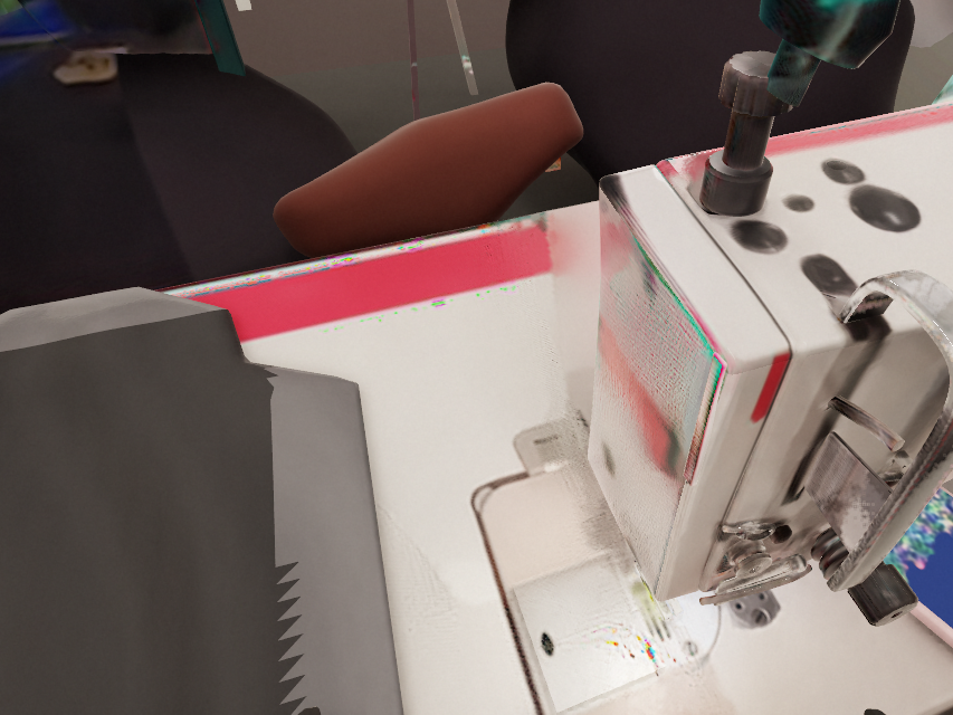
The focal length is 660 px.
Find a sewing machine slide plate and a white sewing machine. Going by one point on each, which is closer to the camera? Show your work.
Sewing machine slide plate: at (600, 610), depth ≈ 32.0 cm
White sewing machine: at (733, 426), depth ≈ 15.2 cm
Compare the depths: 15.2 < 32.0
Answer: white sewing machine
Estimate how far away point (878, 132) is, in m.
0.190
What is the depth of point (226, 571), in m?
0.322
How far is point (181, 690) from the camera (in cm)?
28.5
